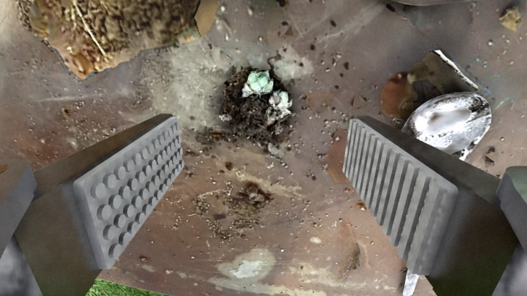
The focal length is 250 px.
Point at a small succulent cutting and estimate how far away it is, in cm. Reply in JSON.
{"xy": [257, 87], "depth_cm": 15.8}
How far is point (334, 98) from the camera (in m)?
0.18
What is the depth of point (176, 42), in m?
0.16
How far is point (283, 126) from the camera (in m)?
0.19
